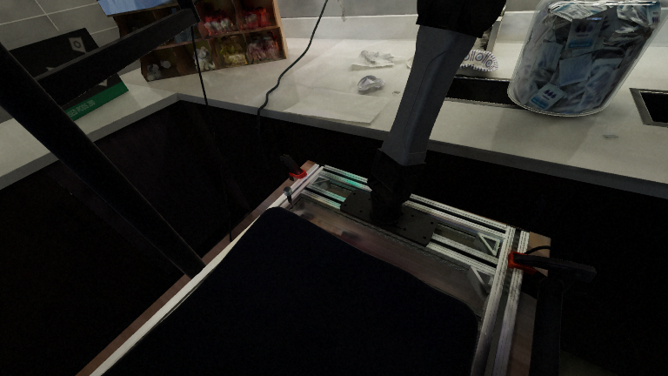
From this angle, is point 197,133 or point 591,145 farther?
point 197,133

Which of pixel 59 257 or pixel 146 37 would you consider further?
pixel 59 257

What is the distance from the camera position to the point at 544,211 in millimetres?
585

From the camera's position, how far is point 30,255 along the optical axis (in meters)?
0.861

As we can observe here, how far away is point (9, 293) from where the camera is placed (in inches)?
33.16

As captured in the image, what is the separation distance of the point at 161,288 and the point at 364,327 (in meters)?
1.457

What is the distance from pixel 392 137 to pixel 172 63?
141.8cm

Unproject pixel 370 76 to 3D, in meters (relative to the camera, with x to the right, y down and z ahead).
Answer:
(0.123, -0.381, 0.871)

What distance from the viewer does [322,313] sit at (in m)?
0.301

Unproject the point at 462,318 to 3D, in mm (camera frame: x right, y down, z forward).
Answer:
(141, 144, 281)

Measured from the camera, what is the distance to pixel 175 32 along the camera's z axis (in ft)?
1.670

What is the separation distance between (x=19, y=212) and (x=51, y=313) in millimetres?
418

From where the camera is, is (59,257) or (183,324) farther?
(59,257)

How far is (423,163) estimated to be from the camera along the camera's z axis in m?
0.448

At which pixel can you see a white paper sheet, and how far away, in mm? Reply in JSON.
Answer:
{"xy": [340, 101], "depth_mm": 817}

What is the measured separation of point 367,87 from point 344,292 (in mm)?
690

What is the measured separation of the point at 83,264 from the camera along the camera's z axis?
993mm

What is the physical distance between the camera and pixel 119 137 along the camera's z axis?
980mm
